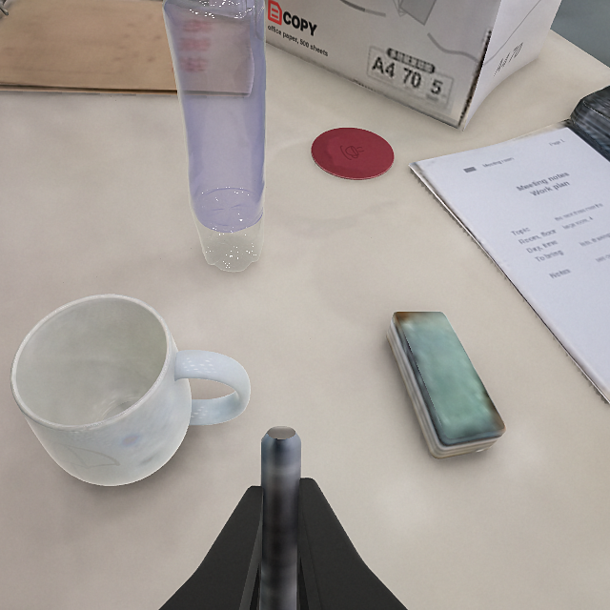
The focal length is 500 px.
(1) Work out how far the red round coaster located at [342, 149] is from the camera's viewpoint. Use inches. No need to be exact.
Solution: about 22 inches
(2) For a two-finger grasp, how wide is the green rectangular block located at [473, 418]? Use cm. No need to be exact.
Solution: about 5 centimeters
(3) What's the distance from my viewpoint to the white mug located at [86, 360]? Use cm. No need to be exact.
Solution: about 33 centimeters
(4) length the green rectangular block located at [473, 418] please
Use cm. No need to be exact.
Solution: about 11 centimeters
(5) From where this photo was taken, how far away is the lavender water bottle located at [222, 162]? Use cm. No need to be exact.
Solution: about 34 centimeters
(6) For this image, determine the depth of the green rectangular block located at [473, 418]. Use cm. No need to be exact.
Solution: about 33 centimeters
